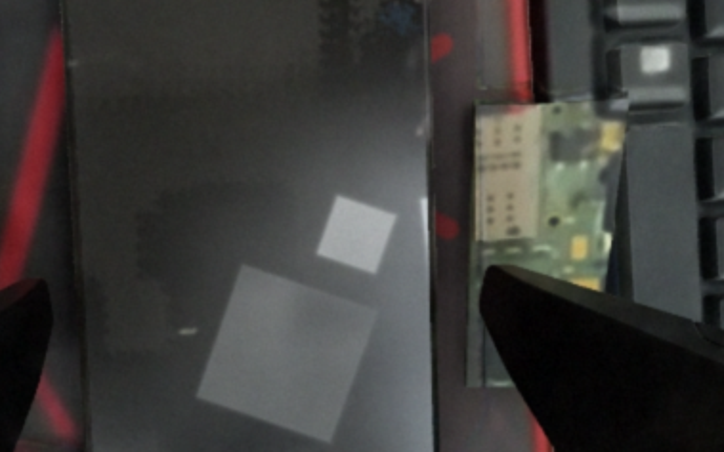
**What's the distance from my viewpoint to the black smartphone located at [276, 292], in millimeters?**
Looks like 116 millimeters.

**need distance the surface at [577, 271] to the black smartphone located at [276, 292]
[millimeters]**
About 68 millimeters apart.

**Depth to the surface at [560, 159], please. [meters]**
I'd estimate 0.140 meters.

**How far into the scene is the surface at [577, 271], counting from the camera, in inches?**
About 5.5 inches from the camera.

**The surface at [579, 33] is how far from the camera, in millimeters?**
It's 146 millimeters away.

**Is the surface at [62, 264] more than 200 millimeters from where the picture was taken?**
No

